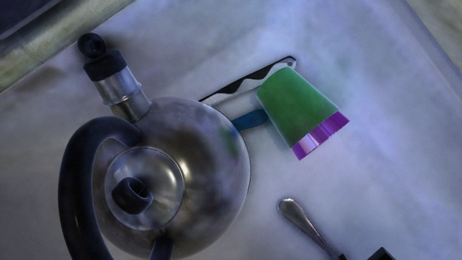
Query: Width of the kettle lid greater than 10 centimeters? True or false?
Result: False
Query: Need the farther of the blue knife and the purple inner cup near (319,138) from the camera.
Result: The blue knife
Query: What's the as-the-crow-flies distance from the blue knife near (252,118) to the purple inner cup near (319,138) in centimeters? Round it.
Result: 10 centimeters
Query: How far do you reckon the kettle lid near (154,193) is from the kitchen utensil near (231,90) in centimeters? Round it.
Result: 19 centimeters
